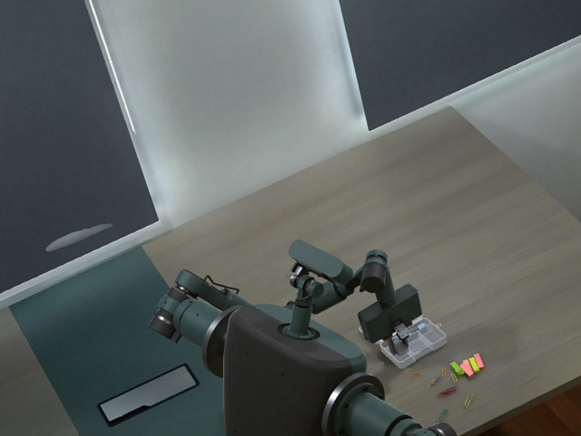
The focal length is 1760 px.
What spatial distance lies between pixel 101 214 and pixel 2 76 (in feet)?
1.744

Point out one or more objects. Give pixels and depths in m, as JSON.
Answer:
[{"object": "flat grey rectangle", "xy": [152, 396], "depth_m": 4.430}]

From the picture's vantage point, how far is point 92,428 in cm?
438.5

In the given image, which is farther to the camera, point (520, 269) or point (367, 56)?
point (367, 56)

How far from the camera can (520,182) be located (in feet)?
15.760

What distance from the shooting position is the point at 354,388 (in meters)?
3.586

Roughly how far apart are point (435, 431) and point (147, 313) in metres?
1.385

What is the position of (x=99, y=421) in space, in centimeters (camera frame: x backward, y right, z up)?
(-440.2, -47.8, -50.8)

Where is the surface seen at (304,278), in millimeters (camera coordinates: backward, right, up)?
(-3680, 29, -126)

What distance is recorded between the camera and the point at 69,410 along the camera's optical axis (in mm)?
4458

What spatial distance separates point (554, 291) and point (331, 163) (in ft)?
2.960

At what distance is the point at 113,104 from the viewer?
4.664 m

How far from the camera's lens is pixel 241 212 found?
195.54 inches

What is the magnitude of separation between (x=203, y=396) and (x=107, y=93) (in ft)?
2.799

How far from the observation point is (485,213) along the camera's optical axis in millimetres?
4732

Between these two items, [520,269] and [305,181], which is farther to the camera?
[305,181]

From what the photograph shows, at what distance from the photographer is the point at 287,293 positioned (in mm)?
4642
